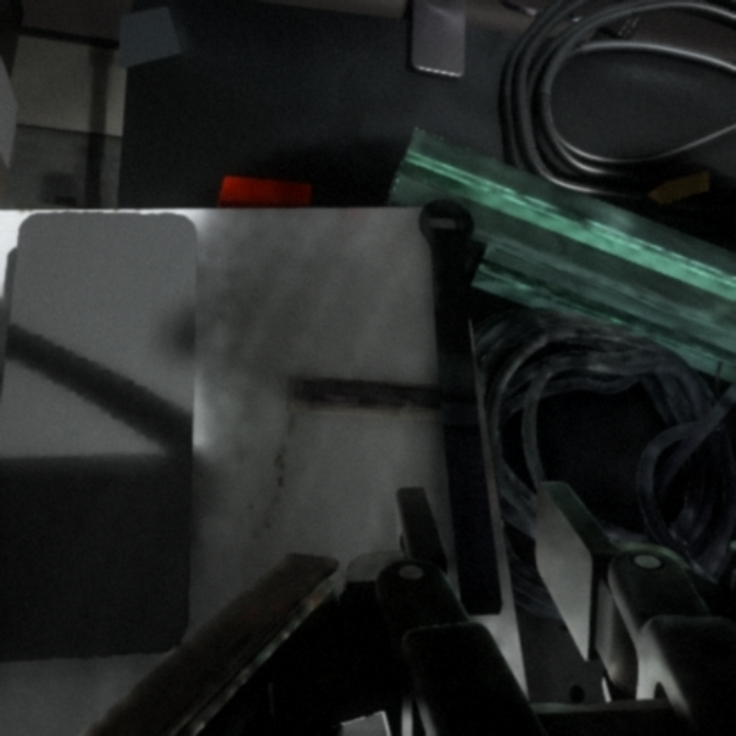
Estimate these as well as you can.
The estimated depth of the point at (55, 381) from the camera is eight inches.
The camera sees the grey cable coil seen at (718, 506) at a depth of twelve inches.
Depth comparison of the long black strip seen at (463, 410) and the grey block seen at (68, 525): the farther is the long black strip.
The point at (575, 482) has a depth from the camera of twelve inches.
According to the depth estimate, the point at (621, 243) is twelve inches from the camera.
